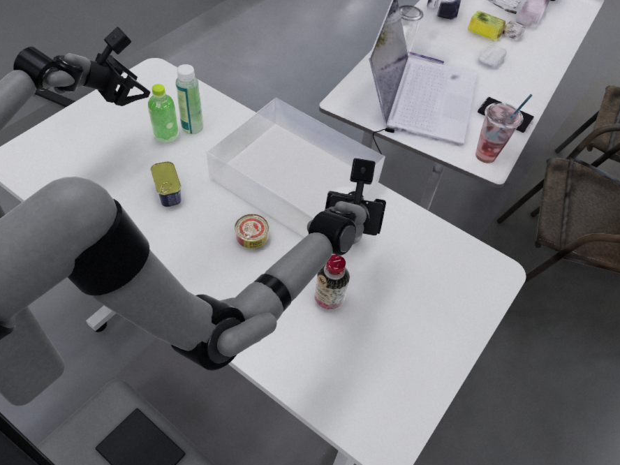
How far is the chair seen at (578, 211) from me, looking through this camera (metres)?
1.88 meters
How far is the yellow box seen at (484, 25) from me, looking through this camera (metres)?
1.98 meters
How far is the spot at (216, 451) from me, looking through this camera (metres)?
1.70 meters
